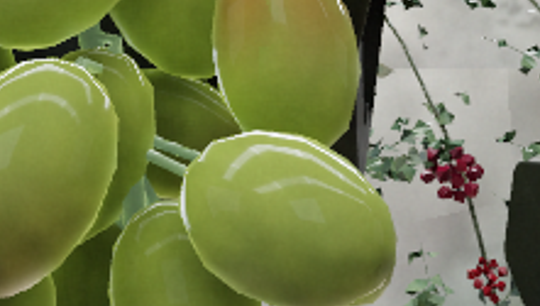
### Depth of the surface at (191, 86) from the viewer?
About 11.8 cm from the camera.

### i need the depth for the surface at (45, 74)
It's roughly 8.3 cm from the lens.

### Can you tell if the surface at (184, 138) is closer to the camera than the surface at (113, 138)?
no

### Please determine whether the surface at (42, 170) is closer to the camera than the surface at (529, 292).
yes

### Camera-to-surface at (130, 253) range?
It's 10.0 cm away.

